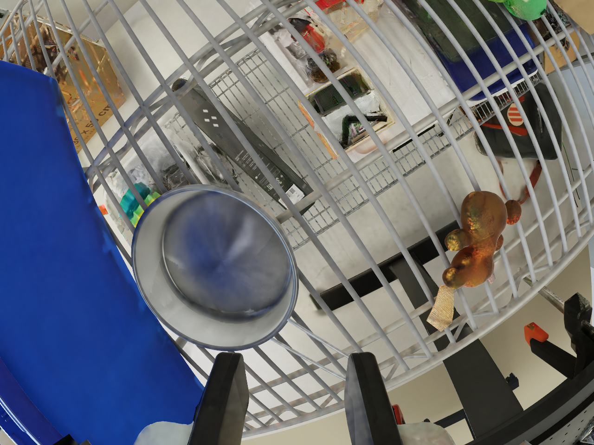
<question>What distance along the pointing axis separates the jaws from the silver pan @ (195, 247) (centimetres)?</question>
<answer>About 9.2 cm</answer>
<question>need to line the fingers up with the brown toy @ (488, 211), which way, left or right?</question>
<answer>Right</answer>
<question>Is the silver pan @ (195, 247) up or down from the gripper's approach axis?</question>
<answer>Up</answer>
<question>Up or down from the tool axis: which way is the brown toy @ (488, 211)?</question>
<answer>Up</answer>
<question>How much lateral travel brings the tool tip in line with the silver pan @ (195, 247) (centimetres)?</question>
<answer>Left by 6.2 cm</answer>
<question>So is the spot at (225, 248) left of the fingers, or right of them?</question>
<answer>Left</answer>
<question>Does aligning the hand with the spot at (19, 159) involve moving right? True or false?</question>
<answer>False</answer>
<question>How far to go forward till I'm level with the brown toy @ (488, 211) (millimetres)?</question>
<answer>About 54 mm</answer>
